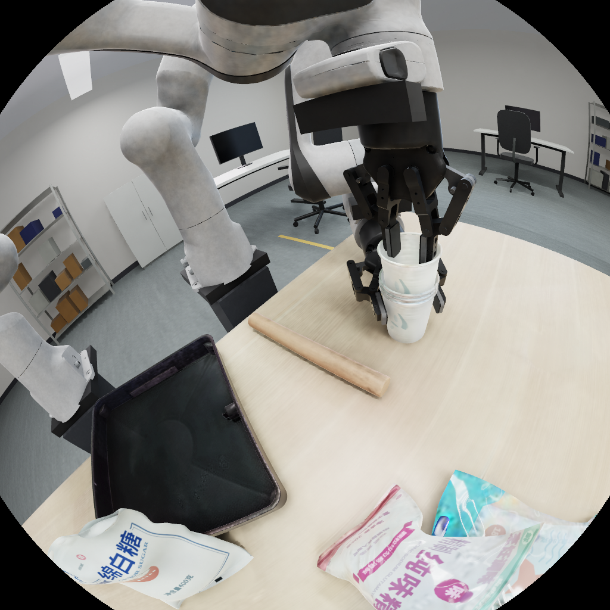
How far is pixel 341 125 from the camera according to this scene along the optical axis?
0.433 feet

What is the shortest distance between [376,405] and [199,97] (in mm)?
579

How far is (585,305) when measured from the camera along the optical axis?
236mm

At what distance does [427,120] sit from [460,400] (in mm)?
282

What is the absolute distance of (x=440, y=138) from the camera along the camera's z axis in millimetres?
149

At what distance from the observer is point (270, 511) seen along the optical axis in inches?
7.26

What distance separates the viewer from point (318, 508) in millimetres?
190

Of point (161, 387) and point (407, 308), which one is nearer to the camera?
point (407, 308)

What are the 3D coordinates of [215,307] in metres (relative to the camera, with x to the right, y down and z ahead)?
(-0.214, 0.005, 0.569)

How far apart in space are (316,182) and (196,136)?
28.0 cm

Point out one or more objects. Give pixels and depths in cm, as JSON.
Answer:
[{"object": "white bag", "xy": [198, 562], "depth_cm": 11.6}, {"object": "wooden rolling pin", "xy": [380, 384], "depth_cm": 25.5}, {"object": "black tray", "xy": [198, 434], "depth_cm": 27.7}, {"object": "cup", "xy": [408, 315], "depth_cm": 27.2}]

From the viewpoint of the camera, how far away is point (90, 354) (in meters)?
0.45

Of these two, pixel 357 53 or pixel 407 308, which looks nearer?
pixel 357 53

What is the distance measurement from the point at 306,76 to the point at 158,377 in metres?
0.44

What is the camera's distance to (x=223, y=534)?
0.18 m

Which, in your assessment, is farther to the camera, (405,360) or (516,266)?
(516,266)

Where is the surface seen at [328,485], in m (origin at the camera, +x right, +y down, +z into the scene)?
(0.024, 0.185, 0.207)

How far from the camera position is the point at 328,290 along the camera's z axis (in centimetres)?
43.8
